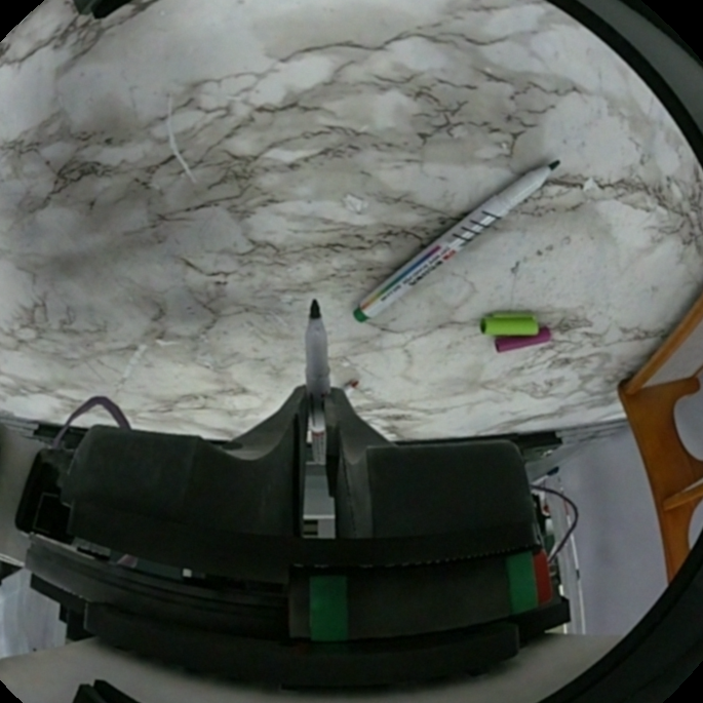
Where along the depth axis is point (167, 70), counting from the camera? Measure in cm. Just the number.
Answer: 7.4
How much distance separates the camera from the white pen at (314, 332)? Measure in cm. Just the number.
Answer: 10.6
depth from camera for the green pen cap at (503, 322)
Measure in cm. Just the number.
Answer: 19.1
